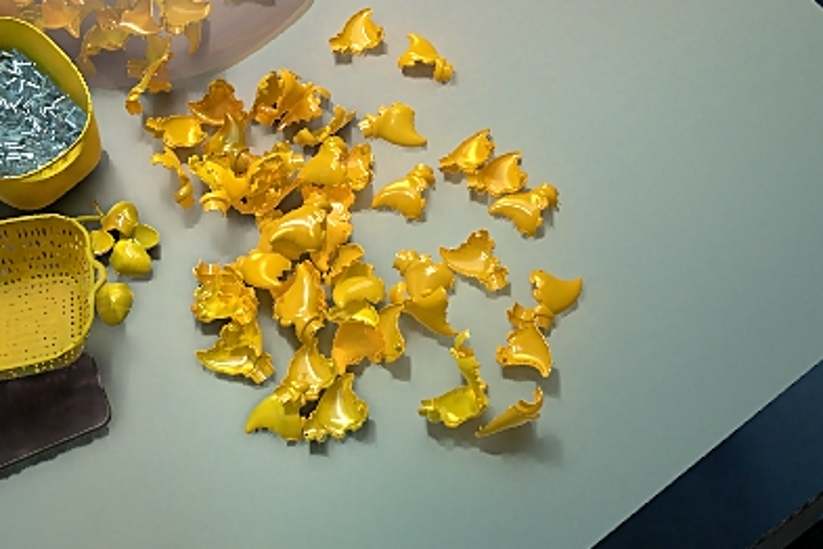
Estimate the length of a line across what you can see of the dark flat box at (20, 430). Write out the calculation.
Physical span ≈ 8.3 cm
Endpoints: (1, 383), (31, 458)
Apparent span = √((31 − 1)² + (458 − 383)²) = 81 px
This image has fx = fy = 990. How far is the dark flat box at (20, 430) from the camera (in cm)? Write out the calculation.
Distance = focal length × physical span / apparent span = 990 × 8.3 / 81 = 101.4 cm
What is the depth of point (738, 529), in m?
1.652
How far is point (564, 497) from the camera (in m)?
0.951
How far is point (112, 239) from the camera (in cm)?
105.6
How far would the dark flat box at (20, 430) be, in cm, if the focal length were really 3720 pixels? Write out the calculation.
Distance = focal length × physical span / apparent span = 3720 × 8.3 / 81 = 381.2 cm
